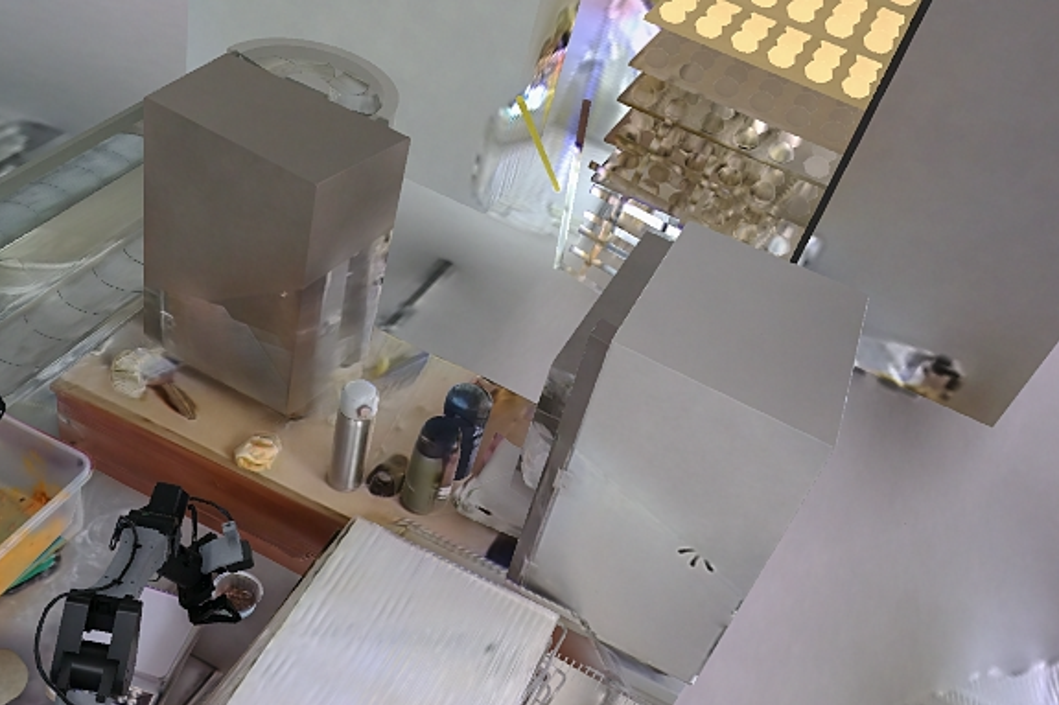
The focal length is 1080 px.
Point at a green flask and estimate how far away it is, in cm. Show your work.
Position in the image: (441, 435)
Endpoints: (410, 459), (456, 470)
Span in pixels = √((456 - 410)² + (470 - 459)²) = 47 px
True span ≈ 8.3 cm
Depth = focal length × true span / span in pixels = 1080 × 8.3 / 47 = 190.7 cm
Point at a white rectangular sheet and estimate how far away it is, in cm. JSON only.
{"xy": [465, 656], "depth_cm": 169.0}
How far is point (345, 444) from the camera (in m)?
1.869
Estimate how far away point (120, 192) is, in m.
2.443
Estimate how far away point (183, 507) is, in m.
1.668
